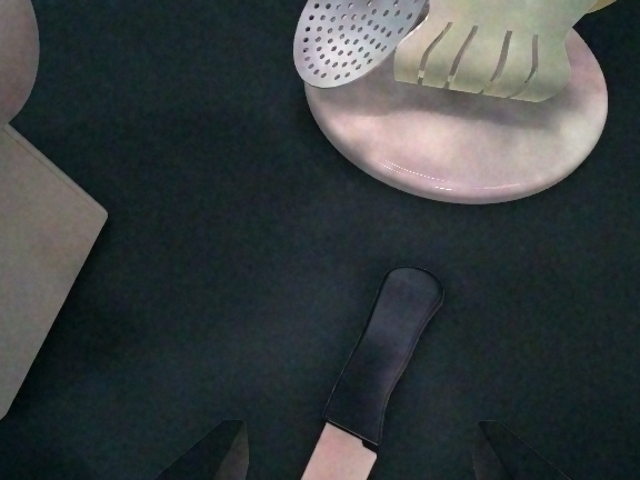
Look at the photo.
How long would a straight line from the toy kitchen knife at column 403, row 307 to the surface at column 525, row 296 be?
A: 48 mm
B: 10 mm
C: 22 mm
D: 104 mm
A
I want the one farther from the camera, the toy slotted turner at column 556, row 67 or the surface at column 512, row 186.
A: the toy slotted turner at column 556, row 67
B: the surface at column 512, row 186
B
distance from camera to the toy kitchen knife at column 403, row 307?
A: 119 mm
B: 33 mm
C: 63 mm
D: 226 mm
A
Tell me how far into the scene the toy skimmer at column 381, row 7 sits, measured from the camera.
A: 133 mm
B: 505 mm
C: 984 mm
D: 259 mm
A
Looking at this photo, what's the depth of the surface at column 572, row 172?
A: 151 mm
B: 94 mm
A
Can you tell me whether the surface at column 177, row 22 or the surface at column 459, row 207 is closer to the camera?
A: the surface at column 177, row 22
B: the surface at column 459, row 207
B
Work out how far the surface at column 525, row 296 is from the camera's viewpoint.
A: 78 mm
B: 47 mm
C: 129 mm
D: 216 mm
C
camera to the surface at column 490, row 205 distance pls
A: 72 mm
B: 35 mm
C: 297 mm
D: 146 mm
D
